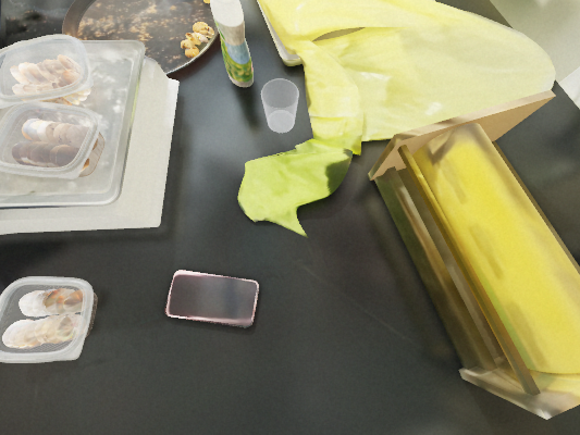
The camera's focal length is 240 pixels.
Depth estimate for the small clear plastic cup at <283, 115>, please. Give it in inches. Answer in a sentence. The depth of the small clear plastic cup at <283, 115> is 19.2 in.
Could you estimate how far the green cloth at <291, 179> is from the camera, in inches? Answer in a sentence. The green cloth at <291, 179> has a depth from the camera of 19.4 in.
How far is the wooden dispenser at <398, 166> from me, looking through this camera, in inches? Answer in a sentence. The range from the camera to the wooden dispenser at <398, 166> is 19.4 in.
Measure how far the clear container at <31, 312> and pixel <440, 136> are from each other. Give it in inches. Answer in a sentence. The segment joining the clear container at <31, 312> and pixel <440, 136> has a length of 28.3 in.
